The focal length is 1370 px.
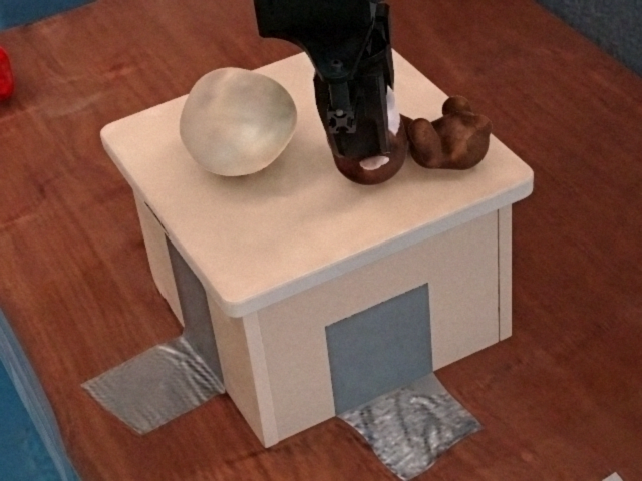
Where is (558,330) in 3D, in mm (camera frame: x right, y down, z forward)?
(116, 44, 669)

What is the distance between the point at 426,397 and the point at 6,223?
273 millimetres

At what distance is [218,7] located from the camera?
36.67 inches

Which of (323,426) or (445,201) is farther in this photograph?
(323,426)

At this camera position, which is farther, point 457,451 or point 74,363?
point 74,363

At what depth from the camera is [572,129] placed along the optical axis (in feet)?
2.60

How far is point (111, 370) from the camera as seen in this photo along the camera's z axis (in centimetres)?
67.5

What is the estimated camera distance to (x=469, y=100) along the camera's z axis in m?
0.82

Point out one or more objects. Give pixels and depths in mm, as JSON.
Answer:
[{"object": "brown plush monkey", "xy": [460, 149], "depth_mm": 593}]

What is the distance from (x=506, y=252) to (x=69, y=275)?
0.24m

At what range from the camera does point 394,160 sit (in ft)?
1.94

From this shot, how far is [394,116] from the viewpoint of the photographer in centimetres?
59.4

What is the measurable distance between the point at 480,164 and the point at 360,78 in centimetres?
8.6

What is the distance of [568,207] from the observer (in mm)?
738

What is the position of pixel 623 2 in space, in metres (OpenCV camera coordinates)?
(0.180, -0.142, 0.817)

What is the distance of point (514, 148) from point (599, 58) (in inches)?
4.13

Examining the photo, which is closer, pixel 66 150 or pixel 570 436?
pixel 570 436

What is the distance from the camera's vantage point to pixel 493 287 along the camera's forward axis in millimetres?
641
